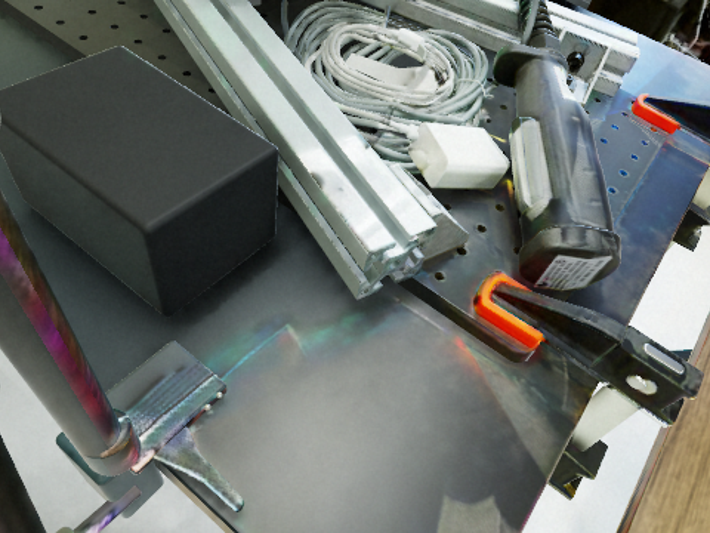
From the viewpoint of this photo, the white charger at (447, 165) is 0.30 m away.
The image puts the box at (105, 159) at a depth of 0.24 m.
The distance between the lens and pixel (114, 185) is 0.23 m.
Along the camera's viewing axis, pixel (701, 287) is 1.40 m out.
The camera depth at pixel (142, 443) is 0.22 m.
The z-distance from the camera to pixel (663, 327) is 1.29 m.
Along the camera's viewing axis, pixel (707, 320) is 0.38 m out.
